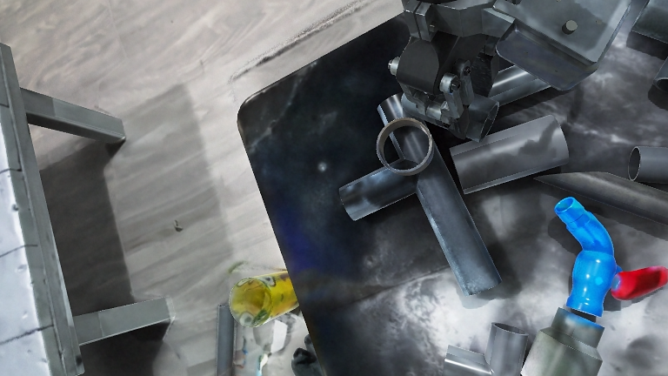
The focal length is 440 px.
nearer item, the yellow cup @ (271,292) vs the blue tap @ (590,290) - The blue tap
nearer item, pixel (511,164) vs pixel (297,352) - Pixel (511,164)
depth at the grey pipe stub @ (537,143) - 32.7 cm
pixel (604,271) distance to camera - 31.8 cm
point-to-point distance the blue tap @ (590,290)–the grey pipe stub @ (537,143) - 11.3 cm
